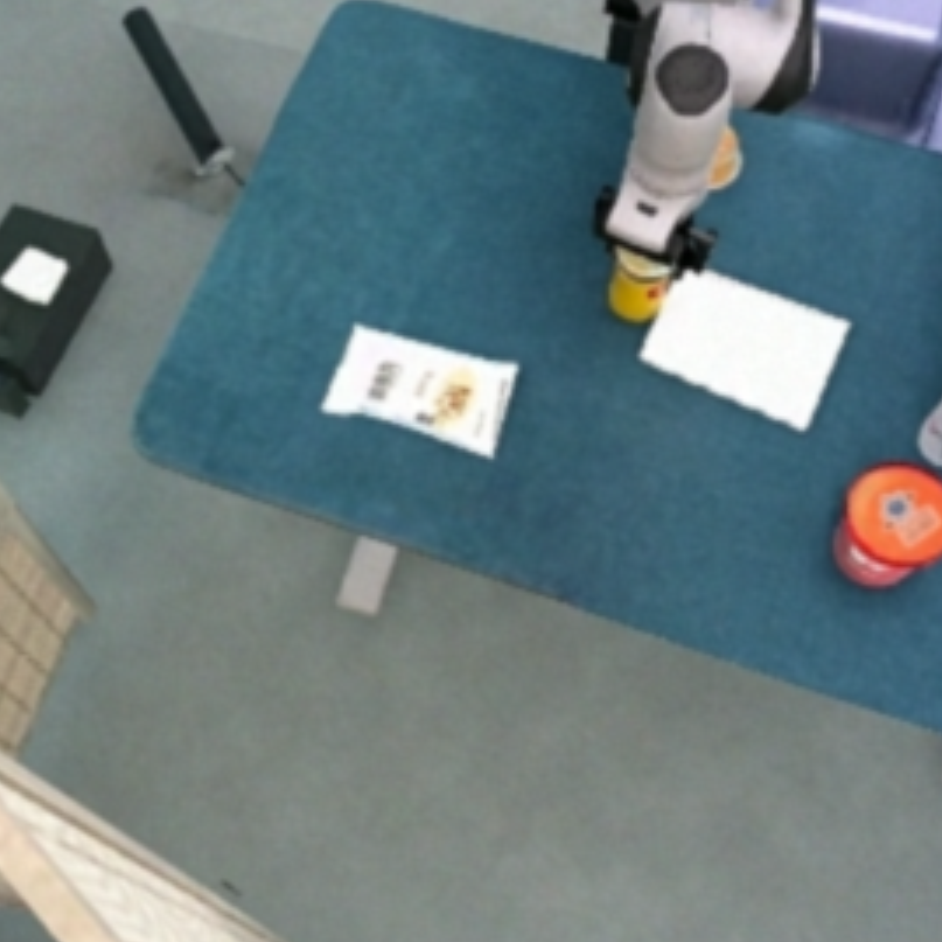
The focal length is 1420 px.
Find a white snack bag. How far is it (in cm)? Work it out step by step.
Pixel: (453, 400)
Endpoints: (340, 366), (503, 411)
Span in pixels = √((503 − 340)² + (411 − 366)²) = 169 px
Real span ≈ 20.4 cm
Distance = focal length × real span ÷ span in pixels = 1420 × 20.4 ÷ 169 = 171.4 cm
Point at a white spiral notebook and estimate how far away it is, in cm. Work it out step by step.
Pixel: (719, 313)
Endpoints: (662, 306), (826, 376)
Span in pixels = √((826 − 662)² + (376 − 306)²) = 178 px
Real span ≈ 20.8 cm
Distance = focal length × real span ÷ span in pixels = 1420 × 20.8 ÷ 178 = 165.9 cm
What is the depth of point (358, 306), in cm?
173.2
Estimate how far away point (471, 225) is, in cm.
176.6
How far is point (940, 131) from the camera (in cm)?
219.8
